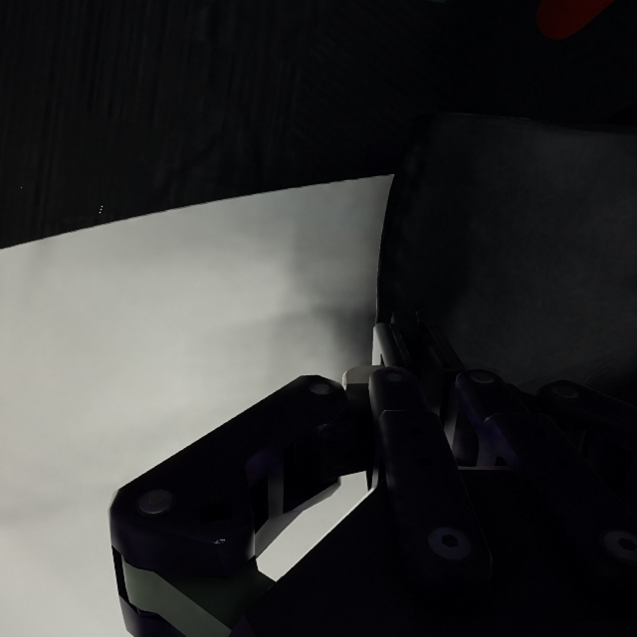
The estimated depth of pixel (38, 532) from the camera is 21 cm.
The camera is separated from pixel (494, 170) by 19 cm.
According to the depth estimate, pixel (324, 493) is 12 cm from the camera.
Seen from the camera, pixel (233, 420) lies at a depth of 11 cm.
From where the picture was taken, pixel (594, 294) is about 21 cm away.
